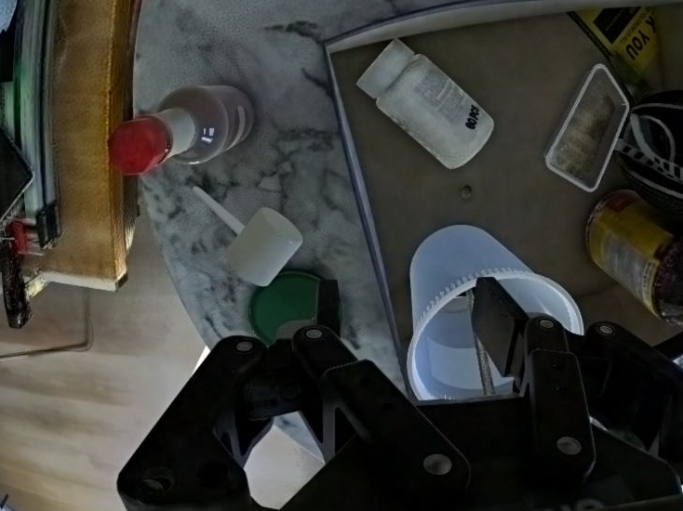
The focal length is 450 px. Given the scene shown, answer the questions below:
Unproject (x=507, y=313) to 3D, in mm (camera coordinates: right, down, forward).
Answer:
(53, 18, 136)

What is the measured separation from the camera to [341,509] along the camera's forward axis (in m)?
0.068

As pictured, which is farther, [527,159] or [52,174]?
[52,174]

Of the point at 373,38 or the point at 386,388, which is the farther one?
the point at 373,38

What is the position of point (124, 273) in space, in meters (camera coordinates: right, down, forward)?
(-0.236, 0.020, 0.453)

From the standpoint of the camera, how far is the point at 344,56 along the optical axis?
0.326m

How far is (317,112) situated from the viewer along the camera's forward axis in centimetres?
34.5

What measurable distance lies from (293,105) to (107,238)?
0.235 meters

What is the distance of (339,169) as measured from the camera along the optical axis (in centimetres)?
36.3

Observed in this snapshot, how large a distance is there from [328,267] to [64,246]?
28.4cm

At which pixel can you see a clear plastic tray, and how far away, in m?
(602, 111), 0.336 m

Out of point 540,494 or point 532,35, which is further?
point 532,35

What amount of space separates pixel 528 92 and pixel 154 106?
0.311 metres

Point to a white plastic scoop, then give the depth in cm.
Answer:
(259, 256), 34.3 cm

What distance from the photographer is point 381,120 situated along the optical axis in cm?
34.5

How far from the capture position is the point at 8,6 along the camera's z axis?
272mm

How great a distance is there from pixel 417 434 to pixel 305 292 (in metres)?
0.323

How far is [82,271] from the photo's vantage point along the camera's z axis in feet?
1.409

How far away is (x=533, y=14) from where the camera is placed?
0.298 meters
